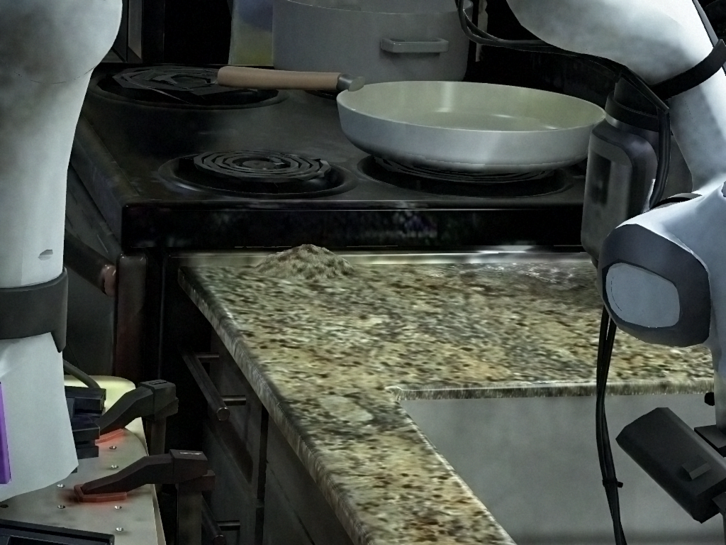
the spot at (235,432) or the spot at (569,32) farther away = the spot at (235,432)
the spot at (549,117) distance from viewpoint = 2.5m
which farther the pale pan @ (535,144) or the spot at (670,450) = the pale pan @ (535,144)
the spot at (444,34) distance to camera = 2.7m
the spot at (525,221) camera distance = 2.2m
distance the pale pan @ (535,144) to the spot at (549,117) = 0.2m
